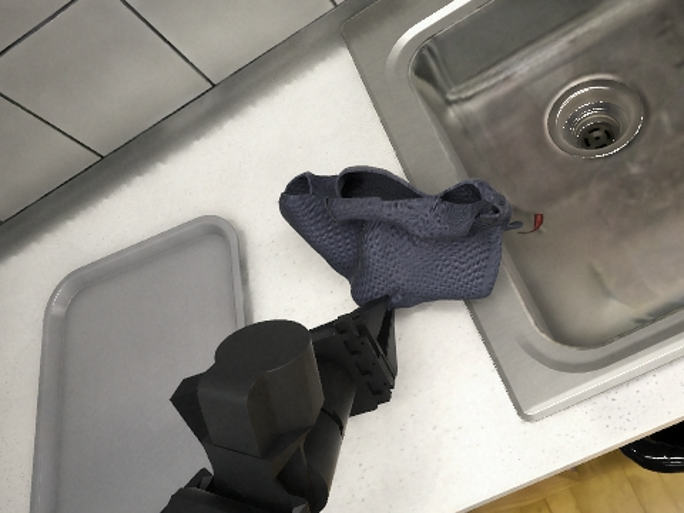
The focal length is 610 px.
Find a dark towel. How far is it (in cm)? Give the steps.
Pixel: (416, 268)
Endpoints: (293, 229), (501, 252)
Size in pixels = √((501 - 293)² + (252 - 229)²) = 209 px
Real size ≈ 19.6 cm
Depth = focal length × real size / size in pixels = 610 × 19.6 / 209 = 57.2 cm
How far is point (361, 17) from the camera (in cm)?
78.1
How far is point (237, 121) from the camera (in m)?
0.811
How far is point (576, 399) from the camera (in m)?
0.520
